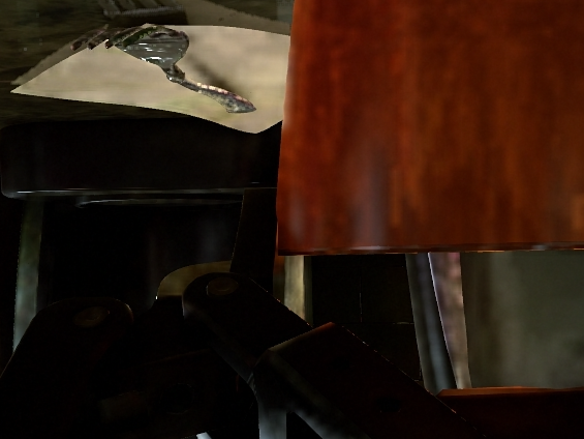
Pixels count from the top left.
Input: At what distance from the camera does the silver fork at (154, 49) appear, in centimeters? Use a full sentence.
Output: Seen from the camera, the silver fork at (154, 49) lies at a depth of 30.4 centimeters.
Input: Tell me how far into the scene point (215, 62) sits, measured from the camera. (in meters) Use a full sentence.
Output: Along the camera's viewing axis, point (215, 62) is 0.345 meters out.
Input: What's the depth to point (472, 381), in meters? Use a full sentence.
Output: The camera is separated from point (472, 381) by 0.226 meters.
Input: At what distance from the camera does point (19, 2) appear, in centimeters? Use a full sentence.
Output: The range from the camera to point (19, 2) is 26.9 centimeters.
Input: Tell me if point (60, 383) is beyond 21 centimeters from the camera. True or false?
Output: False.
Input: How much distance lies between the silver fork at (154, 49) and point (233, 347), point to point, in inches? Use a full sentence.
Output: Measured point to point, the silver fork at (154, 49) and point (233, 347) are 8.7 inches apart.
